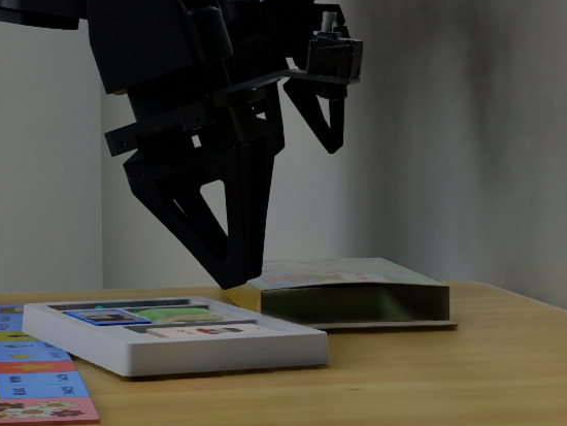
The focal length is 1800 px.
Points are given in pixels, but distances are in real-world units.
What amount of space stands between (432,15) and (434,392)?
65.2 cm

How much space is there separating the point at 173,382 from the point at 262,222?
0.151 metres

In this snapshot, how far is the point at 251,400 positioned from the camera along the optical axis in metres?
0.841

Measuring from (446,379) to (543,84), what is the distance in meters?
0.381

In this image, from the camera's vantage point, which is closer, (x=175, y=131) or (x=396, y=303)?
(x=175, y=131)

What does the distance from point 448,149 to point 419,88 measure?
0.304 feet

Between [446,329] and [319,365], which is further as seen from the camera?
[446,329]

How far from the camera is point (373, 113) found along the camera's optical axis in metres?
1.638

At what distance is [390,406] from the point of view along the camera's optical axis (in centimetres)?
82.4

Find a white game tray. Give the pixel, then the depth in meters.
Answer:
[195,357], 0.909 meters

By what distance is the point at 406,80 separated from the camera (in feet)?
5.042

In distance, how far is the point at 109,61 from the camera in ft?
3.203

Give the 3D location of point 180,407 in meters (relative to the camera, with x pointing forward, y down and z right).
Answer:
(0.823, 0.089, -0.047)

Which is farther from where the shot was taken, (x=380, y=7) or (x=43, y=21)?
(x=380, y=7)

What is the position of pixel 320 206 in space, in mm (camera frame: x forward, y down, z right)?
(1838, -6, 37)

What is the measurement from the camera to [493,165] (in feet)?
4.361

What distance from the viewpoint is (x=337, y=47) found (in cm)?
96.6

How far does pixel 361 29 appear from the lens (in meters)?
1.673
